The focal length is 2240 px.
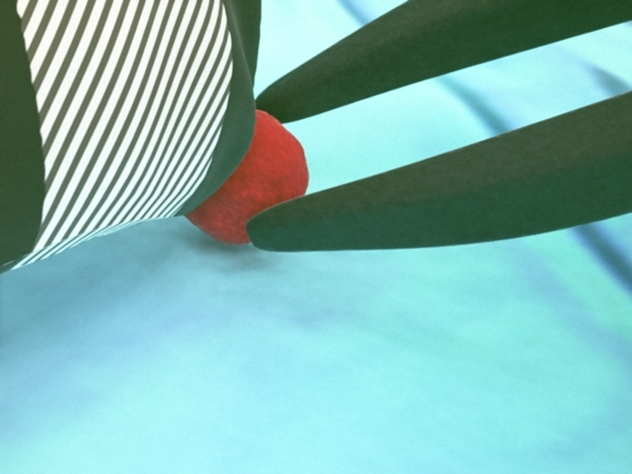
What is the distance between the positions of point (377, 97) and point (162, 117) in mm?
232

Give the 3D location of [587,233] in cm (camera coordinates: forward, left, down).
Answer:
(57.8, -7.0, -0.1)

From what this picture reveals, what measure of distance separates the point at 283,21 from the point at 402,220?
0.20 metres

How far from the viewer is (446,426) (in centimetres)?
46.6

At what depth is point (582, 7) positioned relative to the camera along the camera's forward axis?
521mm

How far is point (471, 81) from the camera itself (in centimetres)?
67.3

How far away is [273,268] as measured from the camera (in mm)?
523

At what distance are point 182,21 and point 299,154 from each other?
0.10m

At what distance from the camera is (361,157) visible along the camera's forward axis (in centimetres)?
59.8

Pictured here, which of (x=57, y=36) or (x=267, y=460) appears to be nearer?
(x=57, y=36)

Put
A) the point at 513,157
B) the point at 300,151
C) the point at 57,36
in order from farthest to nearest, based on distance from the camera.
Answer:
the point at 300,151
the point at 513,157
the point at 57,36

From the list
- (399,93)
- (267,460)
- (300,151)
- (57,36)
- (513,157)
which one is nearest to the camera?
(57,36)

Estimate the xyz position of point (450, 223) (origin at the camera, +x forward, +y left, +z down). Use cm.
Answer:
(48.3, -2.9, -0.3)

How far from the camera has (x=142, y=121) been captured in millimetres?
410

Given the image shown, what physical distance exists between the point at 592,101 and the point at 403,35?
0.16 metres

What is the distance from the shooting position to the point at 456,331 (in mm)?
509

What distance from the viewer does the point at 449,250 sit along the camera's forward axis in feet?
1.81

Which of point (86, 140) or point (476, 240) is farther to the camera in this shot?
point (476, 240)

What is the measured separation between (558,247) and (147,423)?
15.8 cm

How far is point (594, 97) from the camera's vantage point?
0.68 meters

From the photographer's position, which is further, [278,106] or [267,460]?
[278,106]

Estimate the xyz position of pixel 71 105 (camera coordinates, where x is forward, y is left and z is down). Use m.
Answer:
(0.388, 0.042, -0.023)

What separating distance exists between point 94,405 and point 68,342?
0.03 metres
